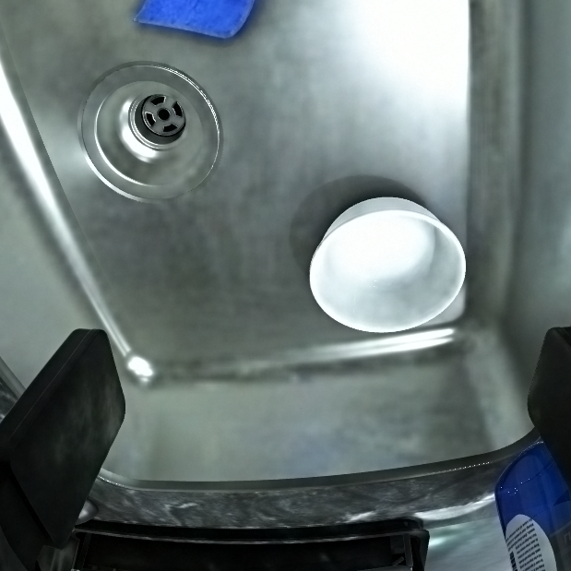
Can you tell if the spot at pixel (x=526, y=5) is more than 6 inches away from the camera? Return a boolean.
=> true
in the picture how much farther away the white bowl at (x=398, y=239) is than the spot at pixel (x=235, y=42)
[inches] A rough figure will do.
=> 3
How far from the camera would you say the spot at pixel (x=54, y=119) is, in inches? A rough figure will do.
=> 13
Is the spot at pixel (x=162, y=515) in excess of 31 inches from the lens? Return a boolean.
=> false
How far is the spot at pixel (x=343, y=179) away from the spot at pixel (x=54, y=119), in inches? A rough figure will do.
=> 9
